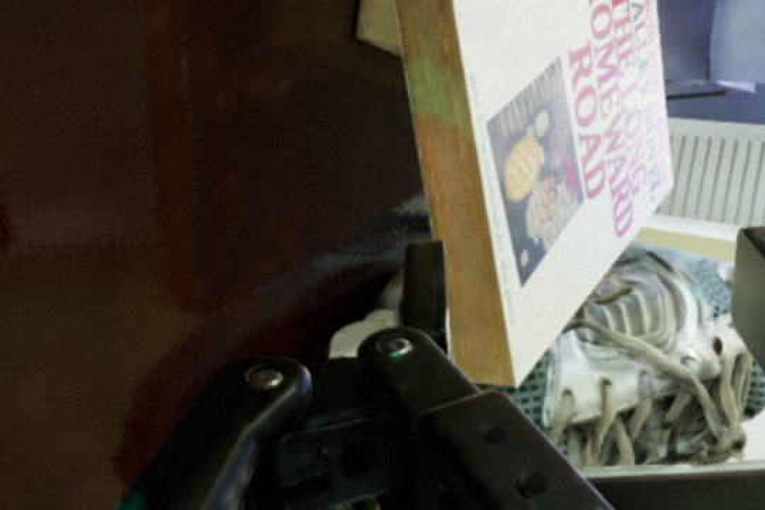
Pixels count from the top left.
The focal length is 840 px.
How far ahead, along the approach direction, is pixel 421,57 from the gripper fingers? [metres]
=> Approximately 0.047 metres.
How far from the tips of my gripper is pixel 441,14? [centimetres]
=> Approximately 7.1 centimetres.
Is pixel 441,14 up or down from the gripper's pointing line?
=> Up.
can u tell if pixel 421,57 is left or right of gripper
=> Left.
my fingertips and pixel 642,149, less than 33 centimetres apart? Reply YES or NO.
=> YES.
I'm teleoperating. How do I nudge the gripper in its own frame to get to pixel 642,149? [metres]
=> Right by 0.051 metres, down by 0.020 metres, forward by 0.158 metres.
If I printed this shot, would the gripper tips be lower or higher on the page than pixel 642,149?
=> Lower.
